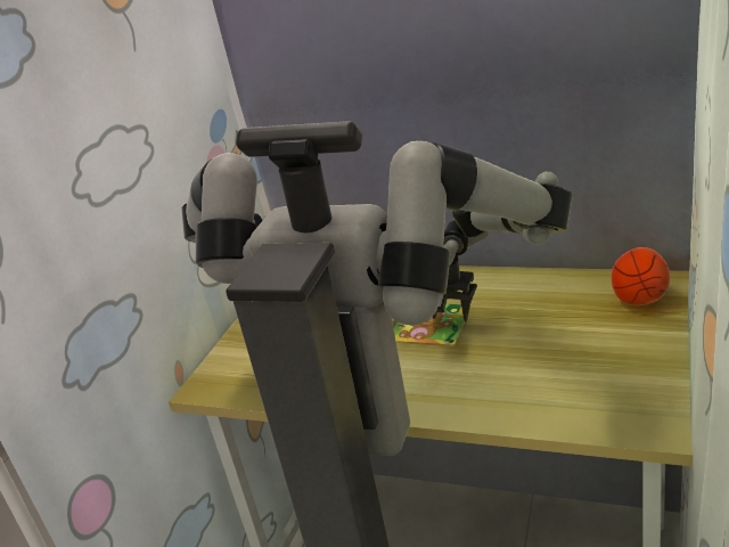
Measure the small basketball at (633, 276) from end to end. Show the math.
Physical size ≈ 11.3 cm
Endpoints: (610, 276), (669, 276)
Size in the image = 669 - 610 = 59 px
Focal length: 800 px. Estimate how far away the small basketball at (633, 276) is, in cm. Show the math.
Distance = focal length * physical size / size in the image = 800 * 11.3 / 59 = 153.2 cm
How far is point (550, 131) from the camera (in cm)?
169.6
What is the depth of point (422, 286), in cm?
108.6
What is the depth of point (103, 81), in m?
1.45
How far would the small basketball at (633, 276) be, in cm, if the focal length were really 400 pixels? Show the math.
Distance = focal length * physical size / size in the image = 400 * 11.3 / 59 = 76.6 cm
